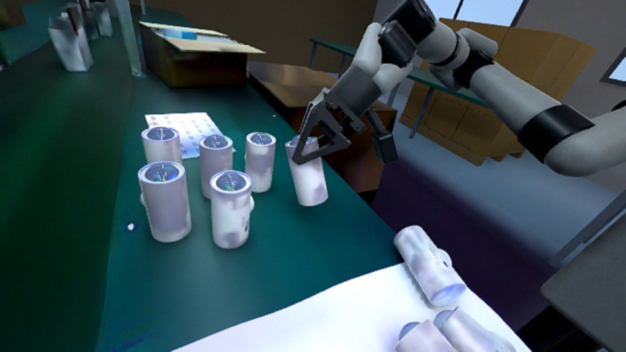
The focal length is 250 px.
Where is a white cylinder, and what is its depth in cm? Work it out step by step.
Location: (308, 177)
Opposite edges: (291, 173), (322, 166)
Apparent span = sqrt((322 - 291)^2 + (173 - 166)^2) = 32 px
Actual span: about 4.7 cm
Distance from the camera = focal length * actual span / apparent span = 250 * 4.7 / 32 = 36.7 cm
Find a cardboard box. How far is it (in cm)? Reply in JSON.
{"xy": [201, 66], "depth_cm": 82.5}
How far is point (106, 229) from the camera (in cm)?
32.6
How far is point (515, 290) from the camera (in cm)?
132.3
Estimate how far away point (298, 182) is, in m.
0.365
